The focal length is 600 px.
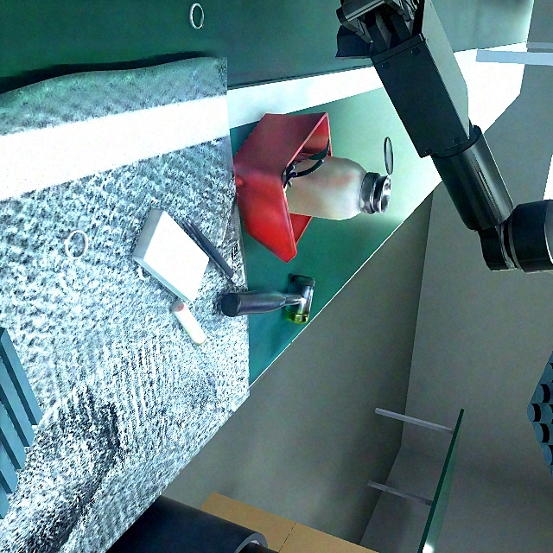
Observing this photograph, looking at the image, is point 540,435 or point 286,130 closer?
point 540,435

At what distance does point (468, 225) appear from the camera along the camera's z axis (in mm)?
548

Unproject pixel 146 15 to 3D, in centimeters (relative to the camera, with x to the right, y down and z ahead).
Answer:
(-9.7, -19.5, 44.6)

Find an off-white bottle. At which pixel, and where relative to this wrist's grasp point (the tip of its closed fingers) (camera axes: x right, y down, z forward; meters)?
[371, 196], offset (0.092, -0.086, 0.479)

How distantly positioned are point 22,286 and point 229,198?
254mm

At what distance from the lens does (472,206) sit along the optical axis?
52.6cm

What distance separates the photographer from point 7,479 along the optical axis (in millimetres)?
92

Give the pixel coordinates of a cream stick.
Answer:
(183, 318)

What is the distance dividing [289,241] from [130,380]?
216 millimetres

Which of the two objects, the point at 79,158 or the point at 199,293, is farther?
the point at 199,293

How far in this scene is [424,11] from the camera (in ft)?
1.46

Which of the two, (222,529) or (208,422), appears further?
(208,422)

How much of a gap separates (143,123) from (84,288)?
0.13 metres

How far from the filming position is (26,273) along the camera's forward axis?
0.36 meters

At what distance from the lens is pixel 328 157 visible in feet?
2.01

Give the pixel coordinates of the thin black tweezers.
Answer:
(219, 260)

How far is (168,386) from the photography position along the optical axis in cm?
53.8

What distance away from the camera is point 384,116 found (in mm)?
1061

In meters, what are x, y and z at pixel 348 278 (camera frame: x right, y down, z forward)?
(0.127, 0.004, 1.045)

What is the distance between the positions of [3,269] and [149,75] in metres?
0.18

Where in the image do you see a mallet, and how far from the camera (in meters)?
(290, 300), 0.730 meters
